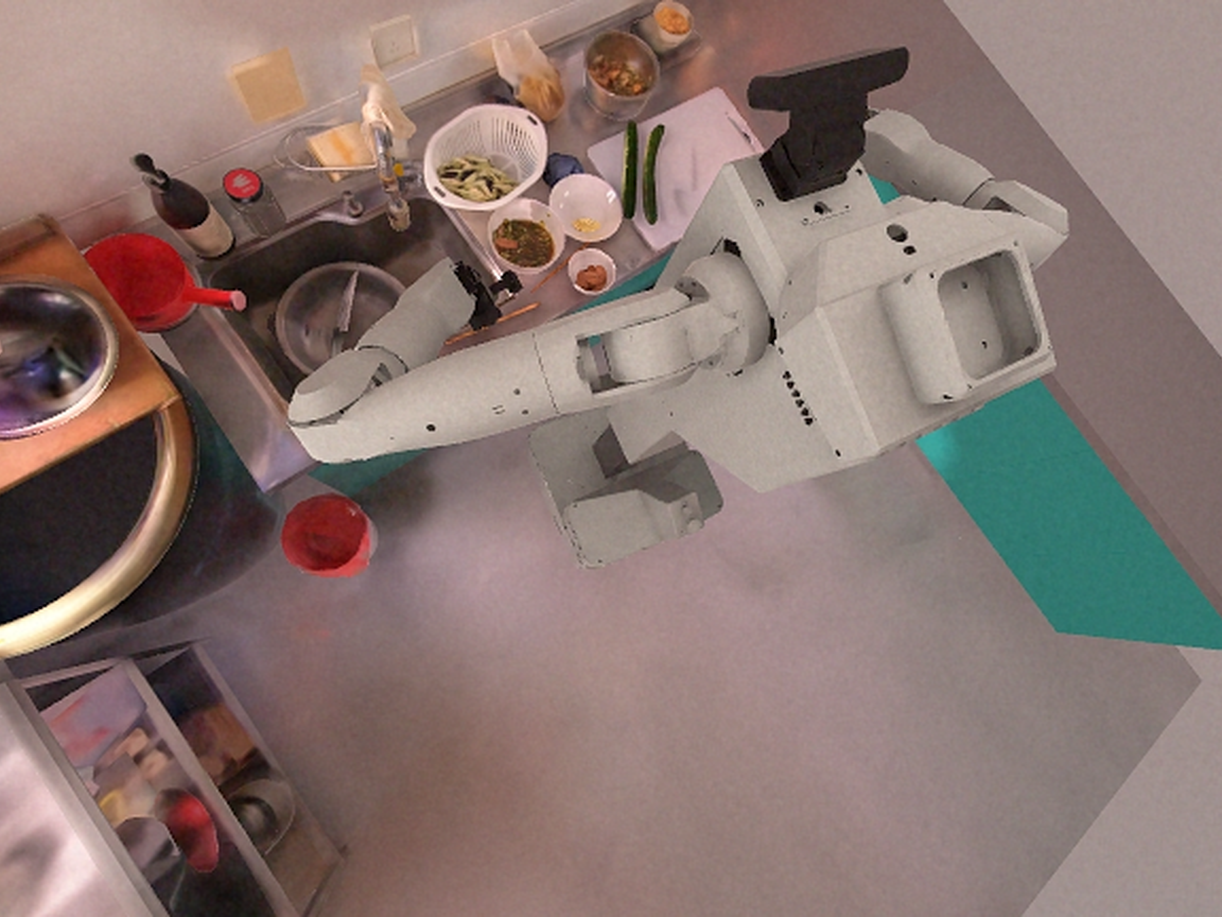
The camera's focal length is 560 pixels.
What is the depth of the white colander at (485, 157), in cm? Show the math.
Actual span ≈ 28.2 cm
Endpoints: (422, 157), (547, 157)
Span in pixels = 547 - 422 = 125 px
Depth = focal length · actual span / span in pixels = 560 · 28.2 / 125 = 126.3 cm
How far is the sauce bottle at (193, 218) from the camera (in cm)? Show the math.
Actual span ≈ 18.5 cm
Endpoints: (166, 191), (230, 255)
Span in pixels = √((230 - 166)² + (255 - 191)²) = 91 px
Depth = focal length · actual span / span in pixels = 560 · 18.5 / 91 = 113.8 cm
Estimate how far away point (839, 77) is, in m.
0.572
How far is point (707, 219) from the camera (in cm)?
72.4
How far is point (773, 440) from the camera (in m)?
0.780
